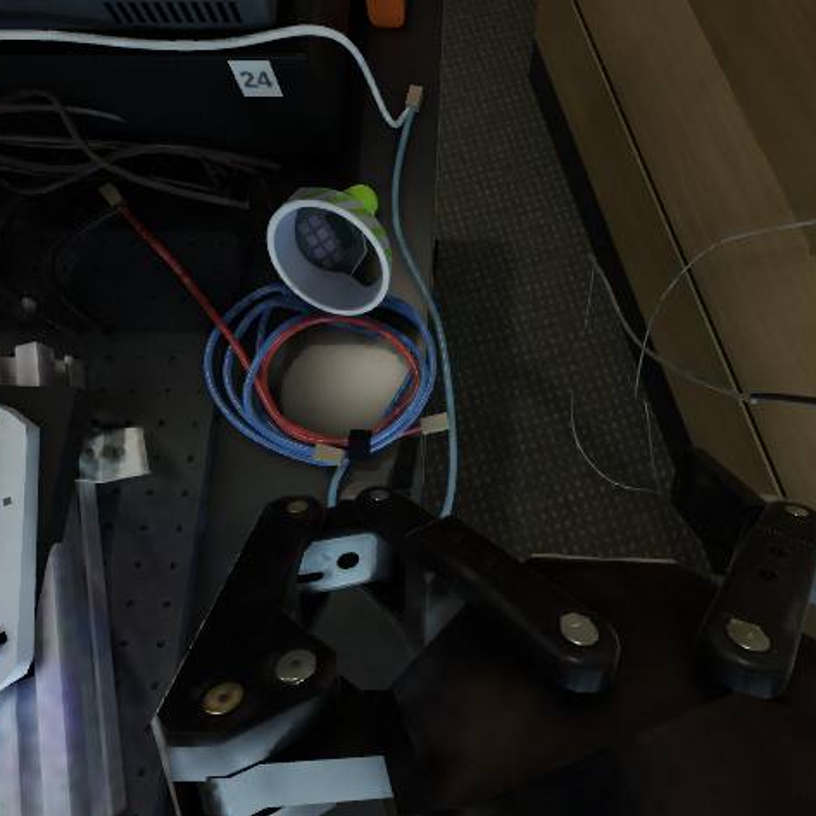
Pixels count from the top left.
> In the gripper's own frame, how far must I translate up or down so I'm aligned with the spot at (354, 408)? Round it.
Go 5 cm down.
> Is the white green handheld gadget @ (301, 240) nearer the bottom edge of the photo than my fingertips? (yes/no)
No.
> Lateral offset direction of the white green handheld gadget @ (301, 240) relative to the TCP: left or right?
Looks like left.
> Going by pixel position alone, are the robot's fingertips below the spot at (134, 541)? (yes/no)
No.
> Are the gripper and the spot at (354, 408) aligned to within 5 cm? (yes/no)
no
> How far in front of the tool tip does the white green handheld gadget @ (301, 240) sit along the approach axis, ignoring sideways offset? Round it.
Approx. 22 cm.
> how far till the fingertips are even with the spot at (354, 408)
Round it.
Still 18 cm.
